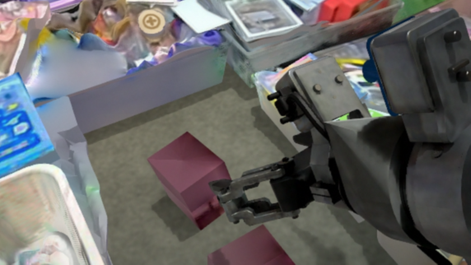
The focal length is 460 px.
<question>Planning a pinch grasp on the round beige trinket: how wide is it?</question>
<answer>41 mm.</answer>
<question>The round beige trinket vs the white tray located at <47, 202>, which is nearer the lens?</question>
<answer>The white tray.</answer>
<question>The white label and the pink box located at <189, 191>: which one is nearer to the camera?</question>
<answer>The pink box.</answer>
